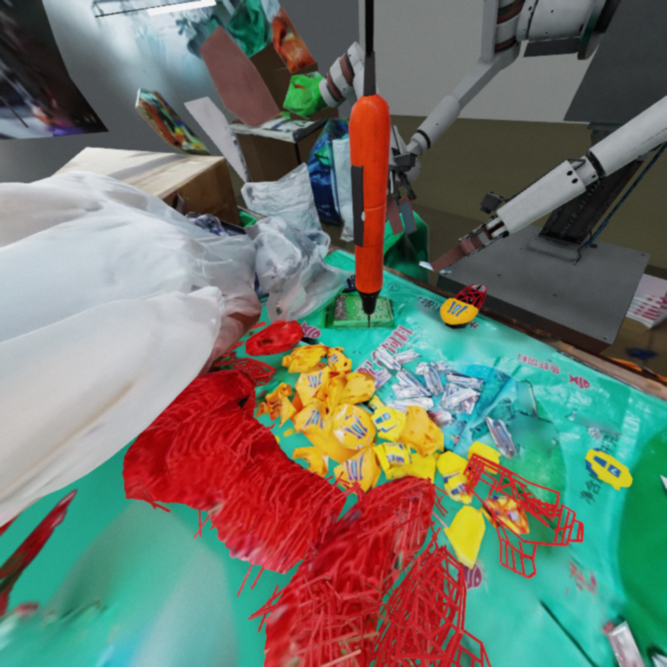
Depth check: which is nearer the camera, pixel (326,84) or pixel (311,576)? pixel (311,576)
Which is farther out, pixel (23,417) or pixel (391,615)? pixel (391,615)
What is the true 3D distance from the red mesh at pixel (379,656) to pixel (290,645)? 91 mm
